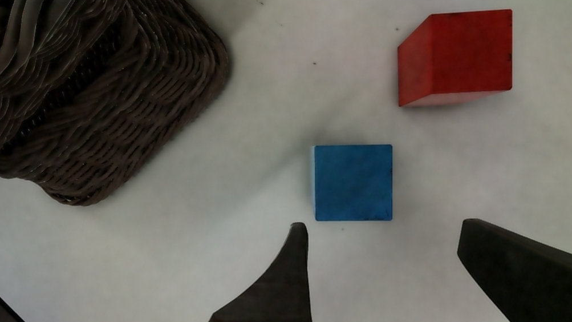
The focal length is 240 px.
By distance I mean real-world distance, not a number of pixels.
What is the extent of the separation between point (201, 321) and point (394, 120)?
24.3 cm

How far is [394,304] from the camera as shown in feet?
0.68

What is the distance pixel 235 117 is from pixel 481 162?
0.684 feet

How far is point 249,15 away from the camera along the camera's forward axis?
20.2 cm

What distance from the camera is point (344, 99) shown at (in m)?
0.20

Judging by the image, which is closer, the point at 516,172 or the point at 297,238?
the point at 297,238

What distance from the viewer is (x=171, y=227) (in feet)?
0.70

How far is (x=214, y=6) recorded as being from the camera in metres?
0.20

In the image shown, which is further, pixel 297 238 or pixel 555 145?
pixel 555 145

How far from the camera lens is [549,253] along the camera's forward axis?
0.264ft

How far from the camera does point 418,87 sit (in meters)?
0.17

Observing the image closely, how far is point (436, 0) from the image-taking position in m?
0.20

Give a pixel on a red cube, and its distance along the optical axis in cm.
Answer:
(433, 73), 15.0 cm

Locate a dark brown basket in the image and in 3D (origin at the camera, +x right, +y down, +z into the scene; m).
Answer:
(80, 116), at (-0.123, -0.026, 0.146)

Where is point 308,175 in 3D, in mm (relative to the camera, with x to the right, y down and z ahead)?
(20, 12, 206)

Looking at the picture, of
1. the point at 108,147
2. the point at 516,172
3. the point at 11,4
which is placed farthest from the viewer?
the point at 516,172

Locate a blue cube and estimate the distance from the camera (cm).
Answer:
(348,186), 15.5 cm

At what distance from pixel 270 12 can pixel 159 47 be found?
0.316ft

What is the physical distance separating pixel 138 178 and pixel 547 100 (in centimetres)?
34.7

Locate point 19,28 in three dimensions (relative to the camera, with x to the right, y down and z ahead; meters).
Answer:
(-0.077, -0.038, 0.071)
